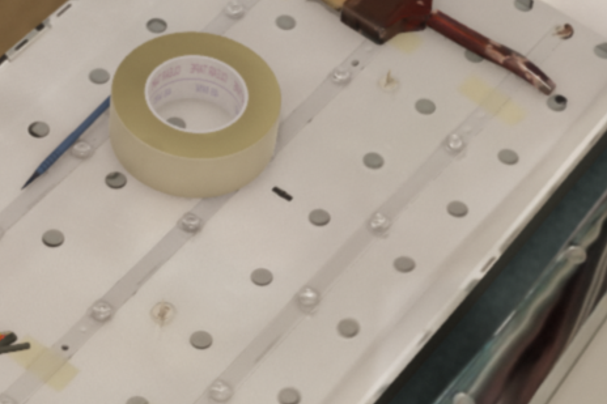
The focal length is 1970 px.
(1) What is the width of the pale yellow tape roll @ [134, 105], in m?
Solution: 0.13 m
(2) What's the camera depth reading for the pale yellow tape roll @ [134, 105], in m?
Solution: 1.52 m
